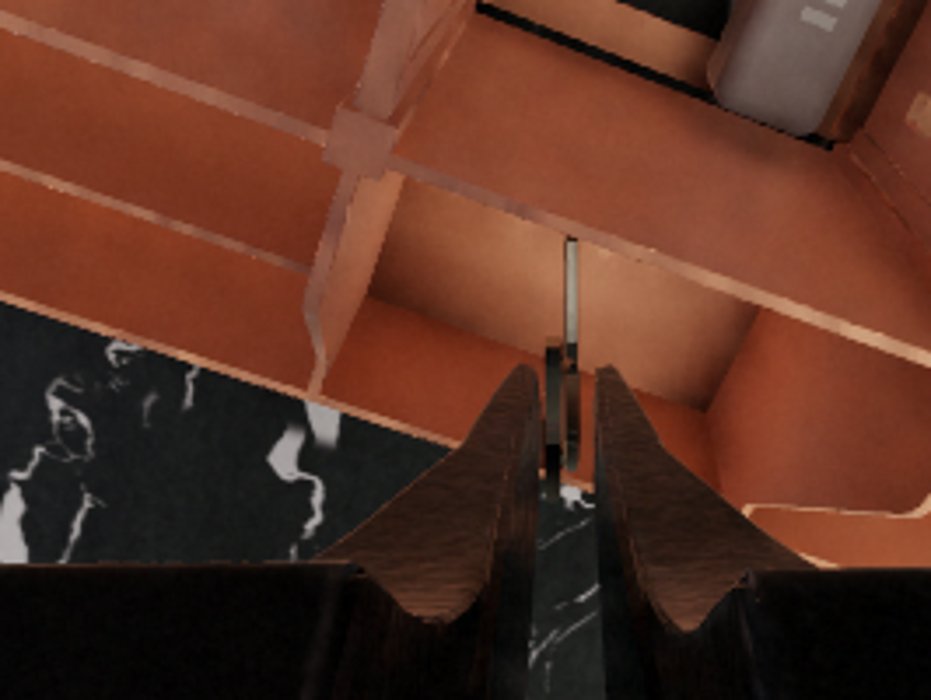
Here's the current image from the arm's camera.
Would the tool's pointing direction hit within 2cm of the spot at (x=838, y=376)?
(1) Yes
(2) No
-> 2
What forward distance along the gripper's axis separates the fingertips from the spot at (x=838, y=376)?
-> 1.0cm
